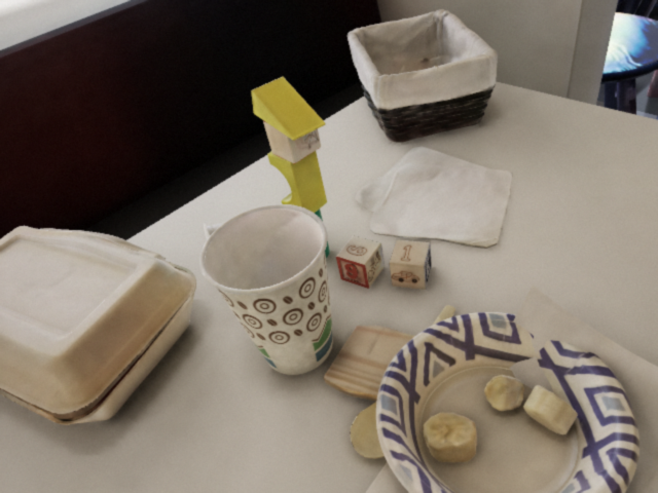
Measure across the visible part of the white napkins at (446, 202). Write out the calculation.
Physical size ≈ 12.3 cm
Opposite edges: (385, 195), (505, 210)
Apparent size = sqrt((505 - 385)^2 + (210 - 195)^2) = 121 px
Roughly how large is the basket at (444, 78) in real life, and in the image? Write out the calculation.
Physical size ≈ 16.0 cm
Opposite edges: (363, 89), (497, 57)
Apparent size = sqrt((497 - 363)^2 + (89 - 57)^2) = 138 px
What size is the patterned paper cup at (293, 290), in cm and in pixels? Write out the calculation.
Physical size ≈ 12.5 cm
Opposite edges: (237, 214), (332, 342)
Apparent size = sqrt((332 - 237)^2 + (342 - 214)^2) = 159 px
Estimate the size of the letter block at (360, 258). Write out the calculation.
Physical size ≈ 4.2 cm
Opposite edges: (353, 283), (367, 239)
Apparent size = sqrt((367 - 353)^2 + (283 - 239)^2) = 46 px
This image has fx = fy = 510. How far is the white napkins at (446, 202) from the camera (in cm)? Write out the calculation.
Depth = focal length * physical size / apparent size = 510 * 12.3 / 121 = 51.8 cm
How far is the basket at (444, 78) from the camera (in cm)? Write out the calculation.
Depth = focal length * physical size / apparent size = 510 * 16.0 / 138 = 59.1 cm
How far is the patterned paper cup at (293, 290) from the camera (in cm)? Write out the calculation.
Depth = focal length * physical size / apparent size = 510 * 12.5 / 159 = 40.1 cm
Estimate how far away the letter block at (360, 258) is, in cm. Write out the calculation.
Depth = focal length * physical size / apparent size = 510 * 4.2 / 46 = 46.6 cm
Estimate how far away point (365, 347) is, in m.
0.402
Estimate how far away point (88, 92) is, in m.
0.977
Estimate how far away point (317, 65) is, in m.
1.261
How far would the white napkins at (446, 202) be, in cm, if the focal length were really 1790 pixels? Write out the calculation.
Depth = focal length * physical size / apparent size = 1790 * 12.3 / 121 = 182.0 cm
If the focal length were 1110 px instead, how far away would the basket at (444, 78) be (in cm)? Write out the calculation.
Depth = focal length * physical size / apparent size = 1110 * 16.0 / 138 = 128.7 cm
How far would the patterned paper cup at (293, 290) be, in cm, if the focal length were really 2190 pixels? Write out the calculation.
Depth = focal length * physical size / apparent size = 2190 * 12.5 / 159 = 172.2 cm
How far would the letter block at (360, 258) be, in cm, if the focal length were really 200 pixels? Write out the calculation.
Depth = focal length * physical size / apparent size = 200 * 4.2 / 46 = 18.3 cm
